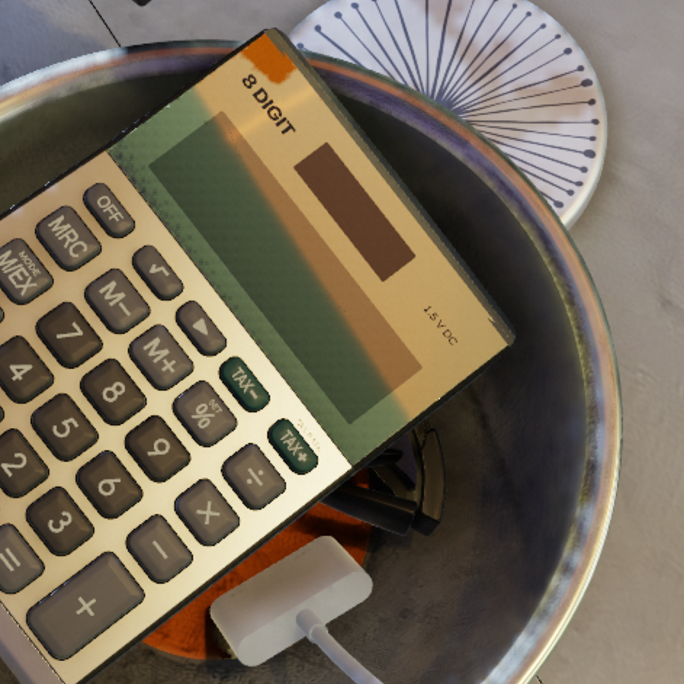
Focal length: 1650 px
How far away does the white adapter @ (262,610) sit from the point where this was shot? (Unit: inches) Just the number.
16.2
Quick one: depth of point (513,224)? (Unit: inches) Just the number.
15.7
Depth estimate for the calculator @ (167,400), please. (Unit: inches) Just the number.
15.5
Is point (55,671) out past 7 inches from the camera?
yes
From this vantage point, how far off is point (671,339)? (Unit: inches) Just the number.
18.1
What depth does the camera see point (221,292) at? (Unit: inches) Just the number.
15.8
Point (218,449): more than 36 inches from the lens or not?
no
